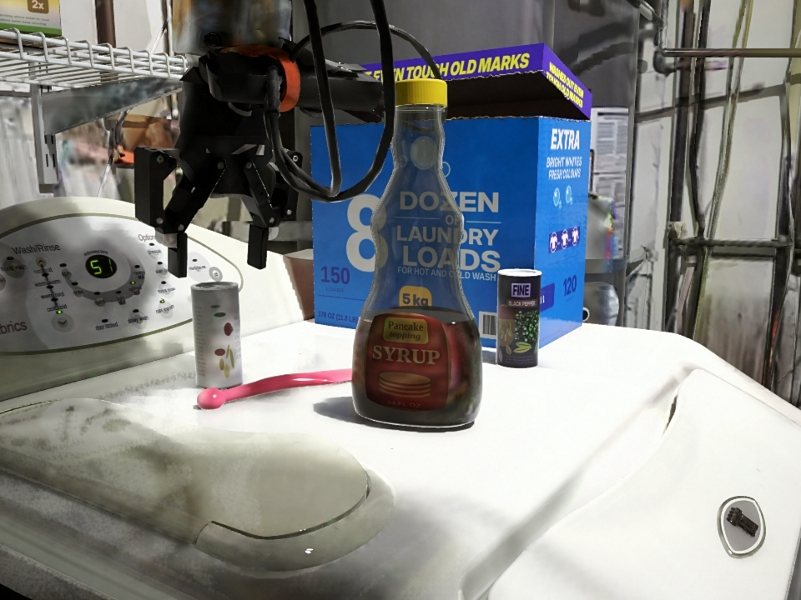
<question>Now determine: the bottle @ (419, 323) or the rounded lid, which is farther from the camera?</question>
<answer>The bottle lies farther out.</answer>
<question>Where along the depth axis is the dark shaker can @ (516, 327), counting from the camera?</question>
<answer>About 687 millimetres from the camera.</answer>
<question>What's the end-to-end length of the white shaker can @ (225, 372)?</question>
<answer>I'd say 96 millimetres.</answer>
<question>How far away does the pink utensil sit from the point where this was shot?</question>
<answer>578 millimetres from the camera.</answer>
